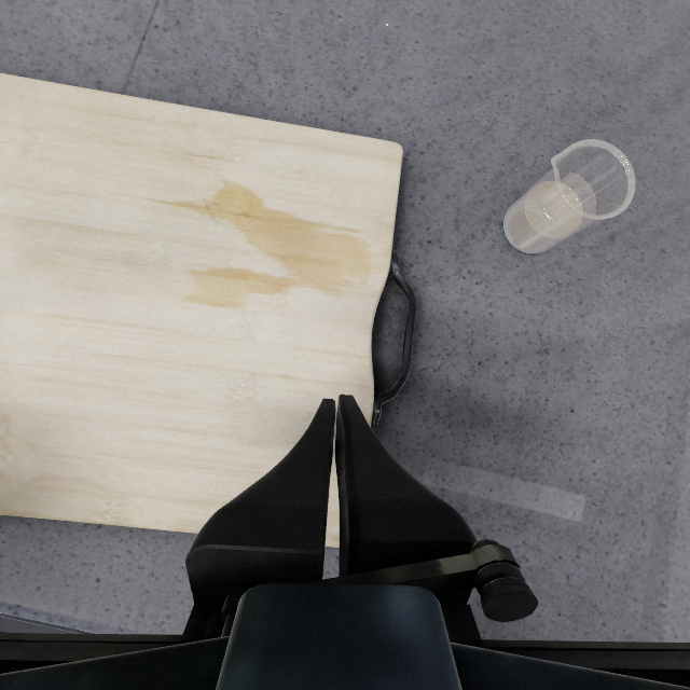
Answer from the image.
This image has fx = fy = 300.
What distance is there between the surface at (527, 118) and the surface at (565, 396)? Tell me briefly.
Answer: Measured point to point, the surface at (527, 118) and the surface at (565, 396) are 8.8 inches apart.
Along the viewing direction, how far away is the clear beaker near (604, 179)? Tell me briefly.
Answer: The z-distance from the camera to the clear beaker near (604, 179) is 7.5 inches.
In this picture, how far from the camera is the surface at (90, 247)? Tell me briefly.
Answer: Measured from the camera, the surface at (90, 247) is 7.6 inches away.
